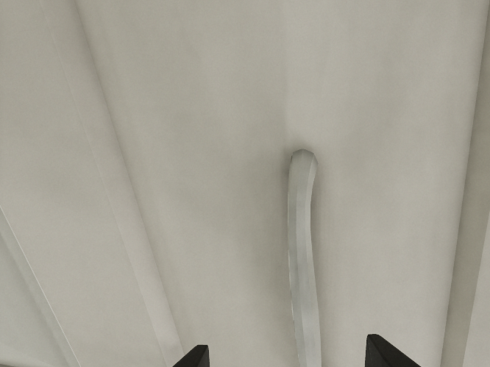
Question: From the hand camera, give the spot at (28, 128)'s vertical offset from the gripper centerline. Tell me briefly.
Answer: 5.1 centimetres up.

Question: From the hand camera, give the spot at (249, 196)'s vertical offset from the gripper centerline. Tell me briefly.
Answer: 3.4 centimetres up.

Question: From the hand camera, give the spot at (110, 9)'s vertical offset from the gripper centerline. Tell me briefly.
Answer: 8.4 centimetres up.

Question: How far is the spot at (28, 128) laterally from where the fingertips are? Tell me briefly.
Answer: Approximately 7.7 centimetres left.

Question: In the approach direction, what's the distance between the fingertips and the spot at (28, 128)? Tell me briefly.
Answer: 3.9 centimetres.

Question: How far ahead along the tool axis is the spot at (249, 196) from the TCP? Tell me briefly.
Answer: 2.7 centimetres more.

